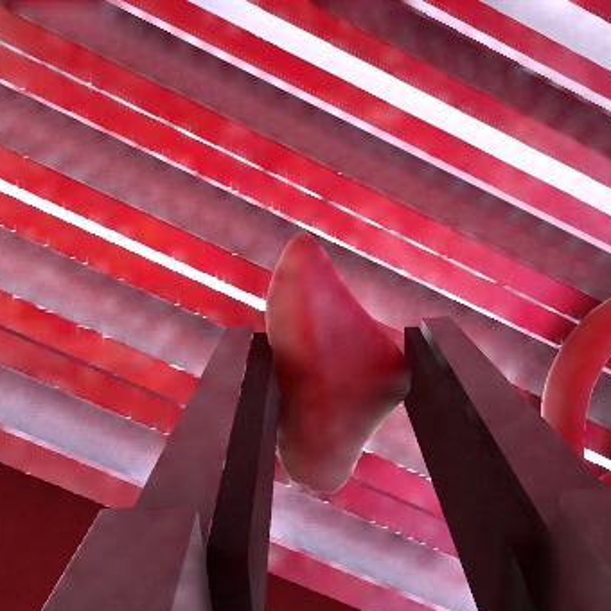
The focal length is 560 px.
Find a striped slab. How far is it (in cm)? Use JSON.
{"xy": [441, 202], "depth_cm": 13.5}
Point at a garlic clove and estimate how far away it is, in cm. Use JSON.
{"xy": [324, 383], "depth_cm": 7.2}
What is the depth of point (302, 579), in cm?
12.0
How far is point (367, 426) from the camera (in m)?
0.076
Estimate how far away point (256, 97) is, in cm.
13.0
